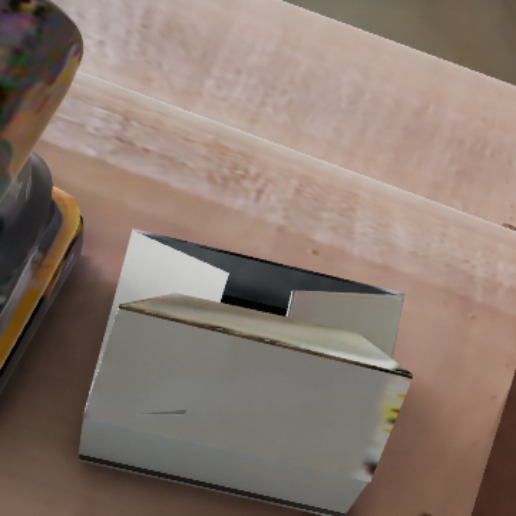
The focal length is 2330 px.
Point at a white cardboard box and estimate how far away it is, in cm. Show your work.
Pixel: (174, 414)
Edges: (101, 343), (397, 414)
Apparent size = √((397 - 101)² + (414 - 343)²) = 304 px
Physical size ≈ 12.9 cm
Distance = focal length · physical size / apparent size = 2330 · 12.9 / 304 = 98.9 cm
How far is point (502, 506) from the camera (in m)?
1.450
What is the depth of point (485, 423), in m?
1.145
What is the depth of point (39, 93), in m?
0.909
